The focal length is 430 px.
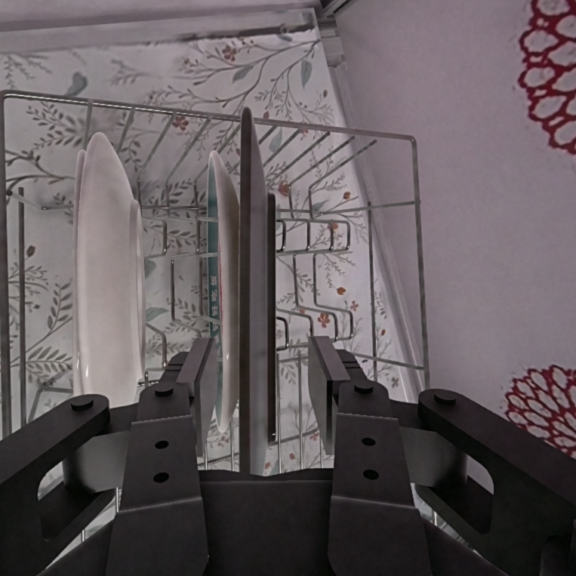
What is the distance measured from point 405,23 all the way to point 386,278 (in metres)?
0.288

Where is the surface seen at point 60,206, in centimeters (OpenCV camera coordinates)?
(-18.2, -6.5, 32.5)

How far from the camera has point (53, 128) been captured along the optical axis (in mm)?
329

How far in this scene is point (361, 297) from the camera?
1.688ft

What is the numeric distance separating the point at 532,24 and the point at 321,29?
226mm

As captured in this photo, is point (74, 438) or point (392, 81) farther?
point (392, 81)

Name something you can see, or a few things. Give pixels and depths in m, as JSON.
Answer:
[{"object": "board", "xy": [257, 245], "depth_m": 0.207}, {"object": "metal wire dish rack", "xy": [6, 431], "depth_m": 0.231}]

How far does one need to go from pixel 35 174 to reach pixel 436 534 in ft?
1.188

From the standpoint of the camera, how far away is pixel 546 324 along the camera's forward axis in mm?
460

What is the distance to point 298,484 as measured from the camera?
0.263 feet

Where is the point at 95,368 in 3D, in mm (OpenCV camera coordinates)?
(-86, 35, 189)

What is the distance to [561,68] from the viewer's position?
0.360 meters

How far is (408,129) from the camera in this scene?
0.495m

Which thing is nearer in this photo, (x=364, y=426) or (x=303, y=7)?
(x=364, y=426)

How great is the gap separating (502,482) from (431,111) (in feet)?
1.498

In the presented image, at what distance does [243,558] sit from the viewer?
0.065 m

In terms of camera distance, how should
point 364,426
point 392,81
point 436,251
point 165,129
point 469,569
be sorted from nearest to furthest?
point 469,569 < point 364,426 < point 165,129 < point 392,81 < point 436,251

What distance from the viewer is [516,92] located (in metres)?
0.393
